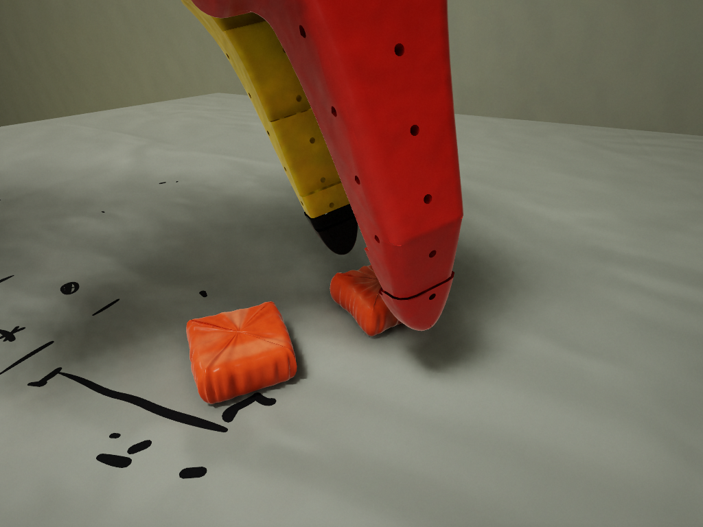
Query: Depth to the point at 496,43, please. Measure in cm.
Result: 41.3
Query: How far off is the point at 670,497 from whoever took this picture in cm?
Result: 6.3
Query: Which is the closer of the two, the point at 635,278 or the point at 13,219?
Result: point at 635,278
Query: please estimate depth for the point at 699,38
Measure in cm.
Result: 35.3
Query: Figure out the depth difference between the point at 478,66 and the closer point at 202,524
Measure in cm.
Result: 37.2
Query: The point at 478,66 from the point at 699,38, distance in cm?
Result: 19.8
